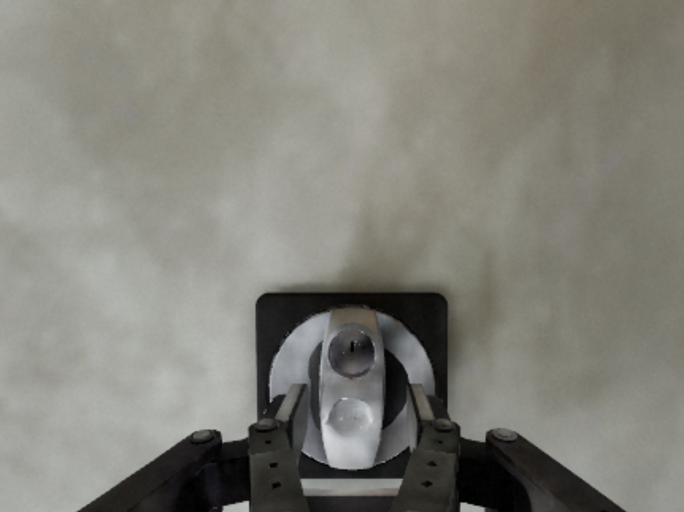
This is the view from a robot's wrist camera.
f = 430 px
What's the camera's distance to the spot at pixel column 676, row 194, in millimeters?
189 mm.
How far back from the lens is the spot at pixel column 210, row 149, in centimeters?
19.8 cm.
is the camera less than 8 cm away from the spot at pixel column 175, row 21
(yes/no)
No.
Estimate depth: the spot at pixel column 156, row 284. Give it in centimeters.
20.4 cm.
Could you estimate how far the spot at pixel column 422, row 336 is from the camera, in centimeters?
19.5 cm.
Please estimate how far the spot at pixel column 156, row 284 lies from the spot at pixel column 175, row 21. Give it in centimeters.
11.8 cm.
